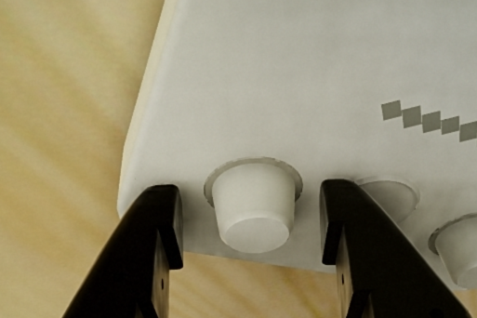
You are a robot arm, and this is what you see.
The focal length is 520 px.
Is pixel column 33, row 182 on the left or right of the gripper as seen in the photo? left
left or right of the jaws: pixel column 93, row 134 left
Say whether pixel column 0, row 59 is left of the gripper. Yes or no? Yes.
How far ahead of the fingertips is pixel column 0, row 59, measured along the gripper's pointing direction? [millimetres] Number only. 16
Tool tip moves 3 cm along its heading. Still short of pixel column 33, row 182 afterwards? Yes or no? No.
